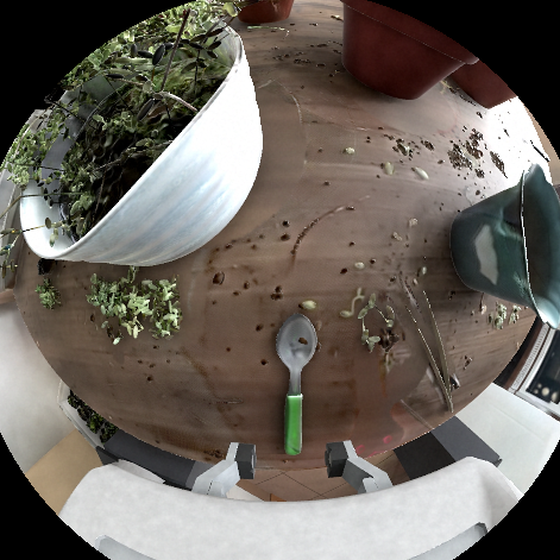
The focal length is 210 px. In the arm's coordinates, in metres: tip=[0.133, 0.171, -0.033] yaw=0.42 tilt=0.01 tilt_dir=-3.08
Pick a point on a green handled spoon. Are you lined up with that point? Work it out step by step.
Green handled spoon: pixel (302, 354)
Going straight down, the gripper lands at: (289, 408)
Error right in the image ≈ 0.009 m
Error up in the image ≈ 0.045 m
Image right, in the arm's axes = (cos(yaw), sin(yaw)) = (cos(0.42), sin(0.42)) = (0.913, 0.408)
Image up, in the arm's axes = (-sin(yaw), cos(yaw)) = (-0.408, 0.913)
Move = error right × image right + error up × image up = 0.009 × (0.913, 0.408) + 0.045 × (-0.408, 0.913) = (-0.010, 0.045) m
Goal = tip + move = (0.133, 0.171) + (-0.010, 0.045) = (0.123, 0.216) m
Distance to move = √((-0.010)² + 0.045²) = 0.046 m
Lined up (within 0.02 m)? 0.046 ≥ 0.02, so no
